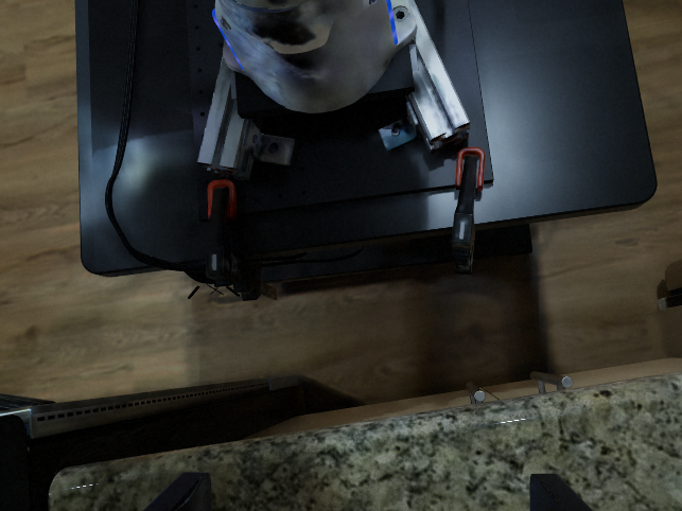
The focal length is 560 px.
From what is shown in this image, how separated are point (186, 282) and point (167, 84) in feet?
2.909

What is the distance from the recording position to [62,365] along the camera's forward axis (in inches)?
58.32

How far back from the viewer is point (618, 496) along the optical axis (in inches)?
15.24

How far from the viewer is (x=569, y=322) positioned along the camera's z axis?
1.282 m

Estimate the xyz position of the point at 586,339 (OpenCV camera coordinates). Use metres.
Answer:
(0.573, 0.198, 1.268)

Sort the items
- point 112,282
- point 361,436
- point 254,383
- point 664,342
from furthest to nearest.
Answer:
1. point 112,282
2. point 664,342
3. point 254,383
4. point 361,436

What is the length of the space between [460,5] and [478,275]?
2.752 feet

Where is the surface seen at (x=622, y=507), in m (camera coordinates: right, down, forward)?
(0.203, 0.182, 0.386)

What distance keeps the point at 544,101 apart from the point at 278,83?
268 millimetres

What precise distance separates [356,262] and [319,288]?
0.158m

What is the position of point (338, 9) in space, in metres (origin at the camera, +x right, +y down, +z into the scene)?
(-0.001, -0.183, 0.425)

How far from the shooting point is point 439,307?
134.0 cm

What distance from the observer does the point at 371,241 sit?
57.7 centimetres

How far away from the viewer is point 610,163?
54.1cm

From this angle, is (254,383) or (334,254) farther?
(334,254)

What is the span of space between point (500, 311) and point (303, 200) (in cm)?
86.8

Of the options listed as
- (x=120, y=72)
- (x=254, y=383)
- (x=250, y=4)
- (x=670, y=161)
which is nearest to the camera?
(x=250, y=4)

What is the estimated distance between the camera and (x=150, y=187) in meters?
0.621

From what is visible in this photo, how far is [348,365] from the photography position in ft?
4.442

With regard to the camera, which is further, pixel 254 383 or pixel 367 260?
pixel 367 260

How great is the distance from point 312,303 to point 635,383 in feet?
3.382

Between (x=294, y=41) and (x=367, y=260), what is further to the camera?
(x=367, y=260)

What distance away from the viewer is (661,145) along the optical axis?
1317 mm
